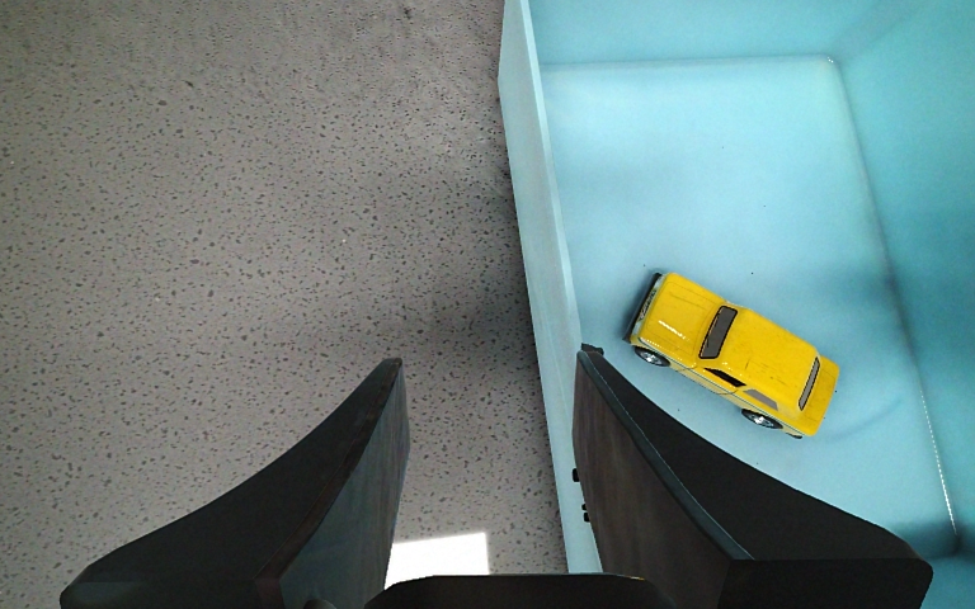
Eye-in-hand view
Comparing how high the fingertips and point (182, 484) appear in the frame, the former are higher.
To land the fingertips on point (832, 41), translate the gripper 21.0 cm to the right, 7.8 cm up and 24.4 cm forward.
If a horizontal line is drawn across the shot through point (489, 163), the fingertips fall below it.
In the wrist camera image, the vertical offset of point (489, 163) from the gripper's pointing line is 1.6 cm up.
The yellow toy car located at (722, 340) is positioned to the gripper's right.
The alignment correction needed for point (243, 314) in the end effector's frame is 12.0 cm to the left and 4.7 cm down.
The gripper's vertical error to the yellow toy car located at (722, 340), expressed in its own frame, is 5.1 cm down.
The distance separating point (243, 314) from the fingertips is 18.4 cm.
